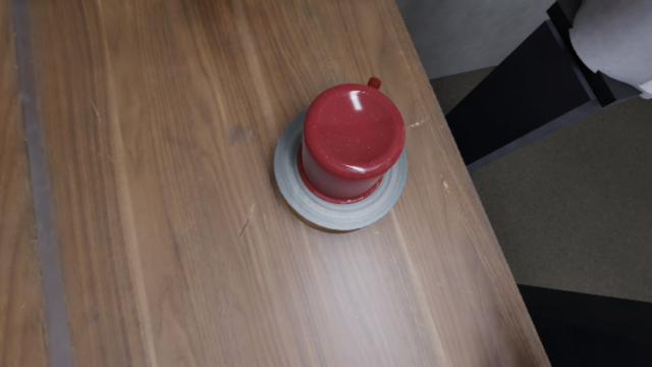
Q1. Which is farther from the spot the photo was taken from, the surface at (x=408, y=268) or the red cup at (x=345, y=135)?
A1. the surface at (x=408, y=268)

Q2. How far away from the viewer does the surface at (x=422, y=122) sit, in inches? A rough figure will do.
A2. roughly 14 inches

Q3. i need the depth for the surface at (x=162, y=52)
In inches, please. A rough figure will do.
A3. roughly 14 inches

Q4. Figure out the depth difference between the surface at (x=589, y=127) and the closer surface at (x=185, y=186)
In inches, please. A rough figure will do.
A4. roughly 43 inches

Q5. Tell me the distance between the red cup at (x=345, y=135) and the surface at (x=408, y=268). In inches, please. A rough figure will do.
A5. roughly 7 inches

